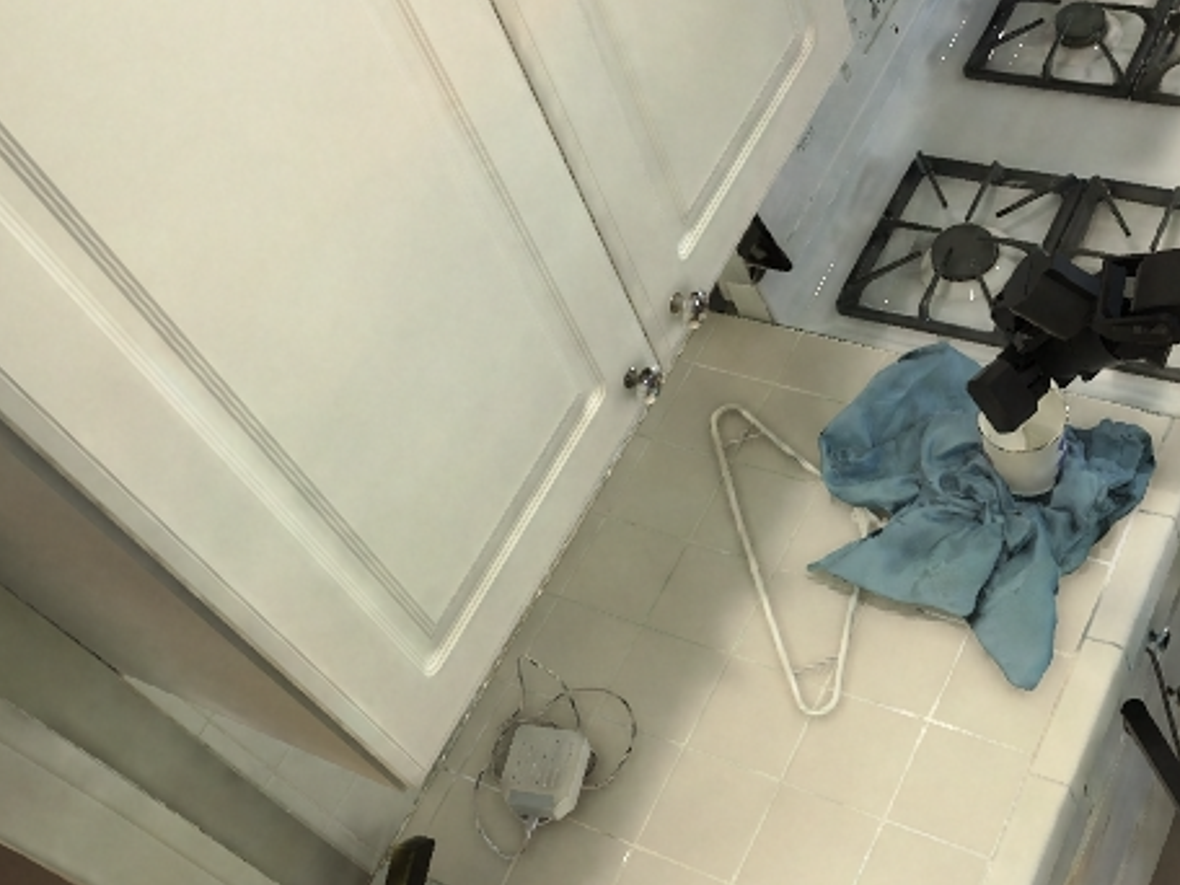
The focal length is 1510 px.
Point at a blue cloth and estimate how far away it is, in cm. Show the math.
Pixel: (914, 441)
Edges: (831, 419), (1086, 561)
Size in pixels = sqrt((1086 - 831)^2 + (561 - 419)^2) = 292 px
Physical size ≈ 32.0 cm
Distance = focal length * physical size / size in pixels = 1510 * 32.0 / 292 = 165.5 cm
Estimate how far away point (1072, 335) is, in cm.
131.3
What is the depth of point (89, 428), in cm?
71.4
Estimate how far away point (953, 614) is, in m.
1.542
